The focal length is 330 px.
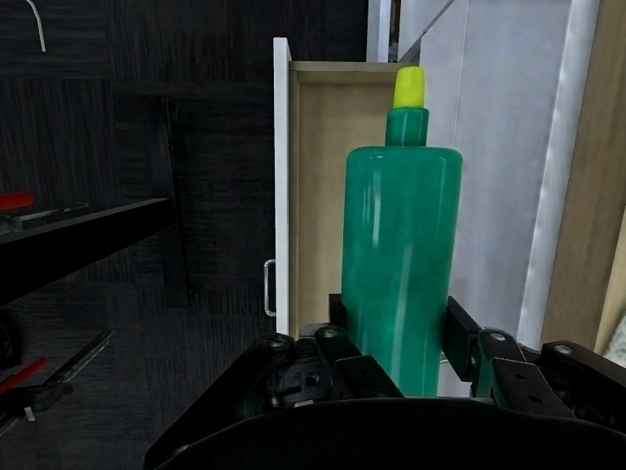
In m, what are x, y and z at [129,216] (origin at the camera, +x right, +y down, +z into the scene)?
(-0.401, -0.040, 0.725)

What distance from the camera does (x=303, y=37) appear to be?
92.5cm

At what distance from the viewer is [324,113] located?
1.829 ft

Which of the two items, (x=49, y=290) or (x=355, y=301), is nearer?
(x=355, y=301)

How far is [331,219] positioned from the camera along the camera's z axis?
59.7 centimetres

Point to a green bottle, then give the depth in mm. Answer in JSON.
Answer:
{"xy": [412, 193], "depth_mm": 123}

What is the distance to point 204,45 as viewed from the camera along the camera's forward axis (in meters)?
0.929

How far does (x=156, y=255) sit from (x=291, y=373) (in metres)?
1.068

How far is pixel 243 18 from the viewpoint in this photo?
915 millimetres

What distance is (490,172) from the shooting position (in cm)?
25.7

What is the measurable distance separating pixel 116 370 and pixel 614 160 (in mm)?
1375

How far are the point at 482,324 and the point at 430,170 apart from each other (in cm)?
19.5

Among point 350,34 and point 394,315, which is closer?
point 394,315

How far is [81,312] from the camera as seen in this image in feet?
3.602

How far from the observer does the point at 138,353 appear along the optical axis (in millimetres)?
1129

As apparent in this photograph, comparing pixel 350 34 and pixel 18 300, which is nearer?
pixel 350 34

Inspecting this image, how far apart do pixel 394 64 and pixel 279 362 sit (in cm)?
47.3

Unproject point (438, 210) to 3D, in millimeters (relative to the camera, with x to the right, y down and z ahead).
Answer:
(47, -9, 126)
